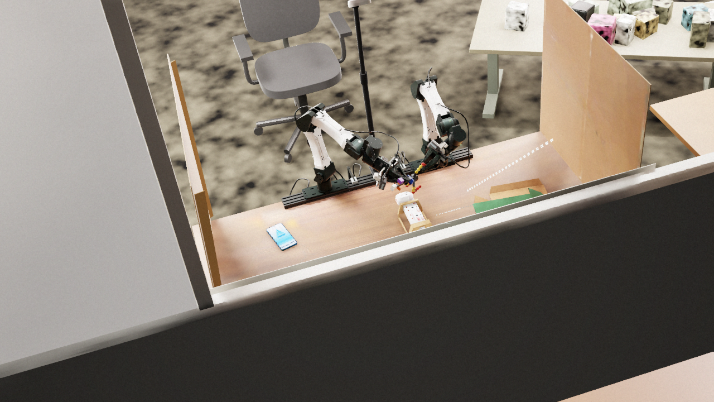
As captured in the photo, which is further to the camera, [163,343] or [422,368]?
[422,368]

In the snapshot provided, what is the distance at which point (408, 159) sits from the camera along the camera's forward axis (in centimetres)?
535.4

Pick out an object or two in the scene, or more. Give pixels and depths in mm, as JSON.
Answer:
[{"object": "phone", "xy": [281, 240], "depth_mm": 3830}]

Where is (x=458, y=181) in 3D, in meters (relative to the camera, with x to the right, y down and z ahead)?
(0.449, -0.085, 4.014)

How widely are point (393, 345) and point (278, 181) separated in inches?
83.02

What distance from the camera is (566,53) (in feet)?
12.213

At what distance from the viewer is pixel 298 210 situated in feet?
13.049

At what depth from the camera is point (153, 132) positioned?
102.33 inches

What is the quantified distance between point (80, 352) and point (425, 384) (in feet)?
4.473

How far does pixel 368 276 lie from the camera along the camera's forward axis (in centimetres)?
315.0

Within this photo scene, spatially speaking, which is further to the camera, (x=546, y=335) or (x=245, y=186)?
(x=245, y=186)

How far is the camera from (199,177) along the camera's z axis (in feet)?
12.539

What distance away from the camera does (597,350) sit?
12.540 feet

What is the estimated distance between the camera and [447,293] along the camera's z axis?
3.324 m

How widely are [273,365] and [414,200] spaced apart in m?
0.973

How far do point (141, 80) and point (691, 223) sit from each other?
216.0 centimetres

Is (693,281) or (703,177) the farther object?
(693,281)

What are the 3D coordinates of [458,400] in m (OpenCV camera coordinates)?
(0.420, 0.820, 3.752)
